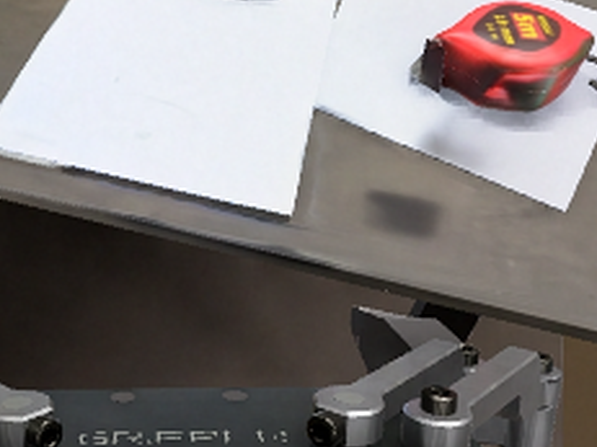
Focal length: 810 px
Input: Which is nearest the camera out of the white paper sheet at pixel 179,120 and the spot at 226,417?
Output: the spot at 226,417
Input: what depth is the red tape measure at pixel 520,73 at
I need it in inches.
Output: 20.6 inches
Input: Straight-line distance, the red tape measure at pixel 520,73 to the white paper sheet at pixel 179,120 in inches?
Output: 8.0 inches
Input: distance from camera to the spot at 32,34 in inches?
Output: 21.6 inches
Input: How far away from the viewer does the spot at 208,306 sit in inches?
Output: 48.3 inches
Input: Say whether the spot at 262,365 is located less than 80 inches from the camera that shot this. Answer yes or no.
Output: yes
